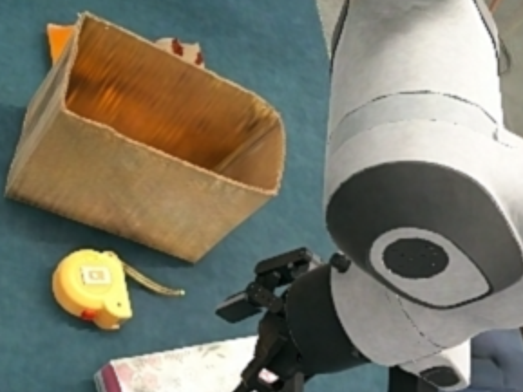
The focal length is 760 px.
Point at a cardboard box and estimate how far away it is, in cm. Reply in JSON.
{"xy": [104, 105], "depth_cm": 82.7}
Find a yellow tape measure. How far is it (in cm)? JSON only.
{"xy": [96, 291], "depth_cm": 72.9}
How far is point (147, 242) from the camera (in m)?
0.826
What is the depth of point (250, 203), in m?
0.766
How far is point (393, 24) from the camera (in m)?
0.408
